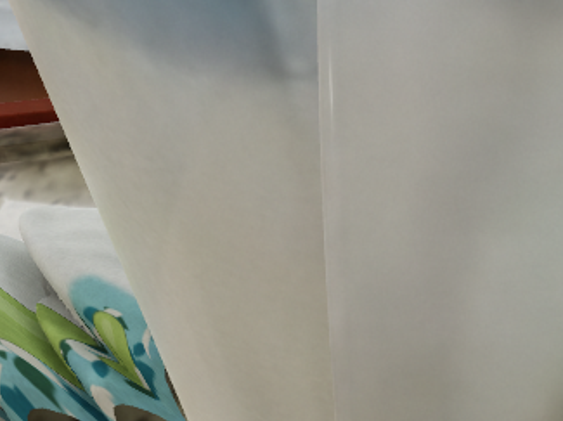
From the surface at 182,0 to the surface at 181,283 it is 6 centimeters.
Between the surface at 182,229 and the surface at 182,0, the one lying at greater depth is the surface at 182,229.
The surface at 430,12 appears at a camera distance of 9 centimeters.
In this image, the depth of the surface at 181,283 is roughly 18 centimeters.
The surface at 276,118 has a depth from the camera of 13 centimeters.
